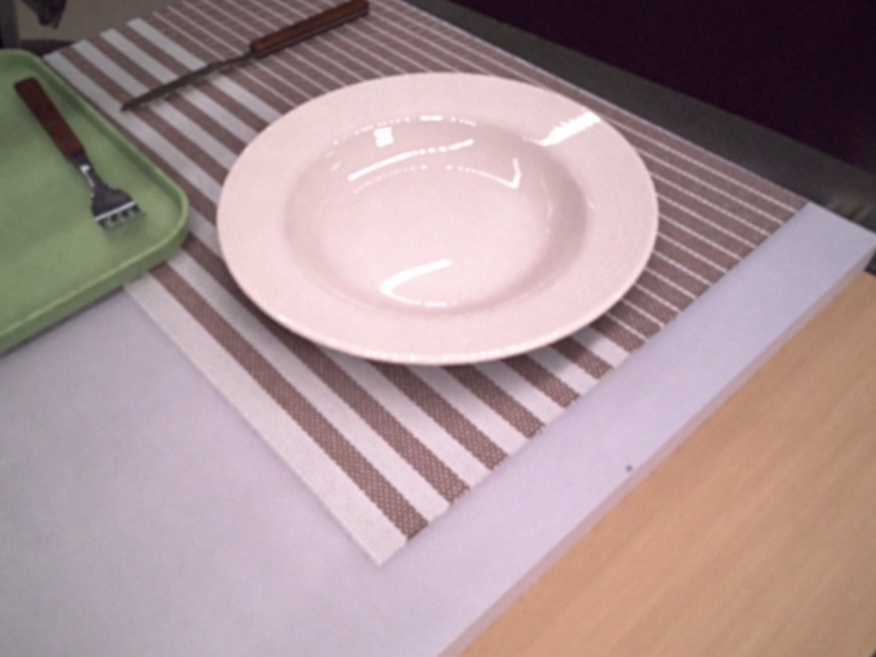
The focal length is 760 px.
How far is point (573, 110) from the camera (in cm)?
41.3
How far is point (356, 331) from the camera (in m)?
0.322
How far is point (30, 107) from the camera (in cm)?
48.5
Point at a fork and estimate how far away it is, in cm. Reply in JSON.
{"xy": [111, 199], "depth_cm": 43.0}
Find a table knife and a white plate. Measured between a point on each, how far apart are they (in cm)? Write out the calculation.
Table knife: at (298, 34), depth ≈ 53.7 cm
White plate: at (503, 198), depth ≈ 40.8 cm
Difference across the image ≈ 18.8 cm
Depth difference = 53.7 − 40.8 = 12.9 cm
Total distance = √(difference across the image² + depth difference²) = √(18.8² + 12.9²) = 22.8 cm
